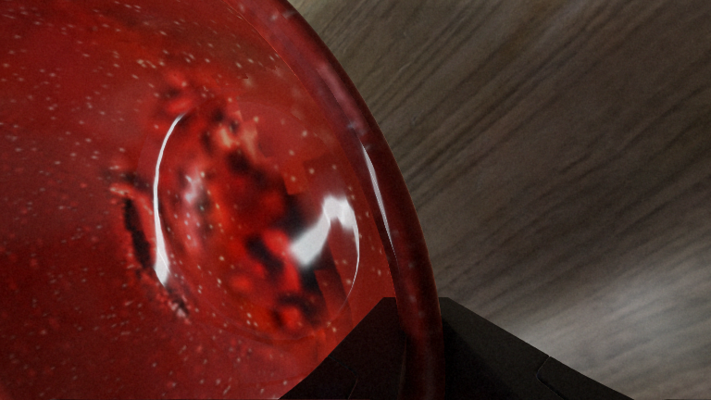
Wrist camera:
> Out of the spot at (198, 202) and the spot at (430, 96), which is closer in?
the spot at (198, 202)
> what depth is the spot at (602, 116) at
19.2cm
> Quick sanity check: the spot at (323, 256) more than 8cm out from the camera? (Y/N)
Y
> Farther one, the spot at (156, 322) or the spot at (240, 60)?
the spot at (156, 322)
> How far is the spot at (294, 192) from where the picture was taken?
15.3cm
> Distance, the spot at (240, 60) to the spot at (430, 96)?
10.9cm
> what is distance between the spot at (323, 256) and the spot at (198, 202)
4.8cm
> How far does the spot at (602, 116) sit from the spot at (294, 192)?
11.8cm
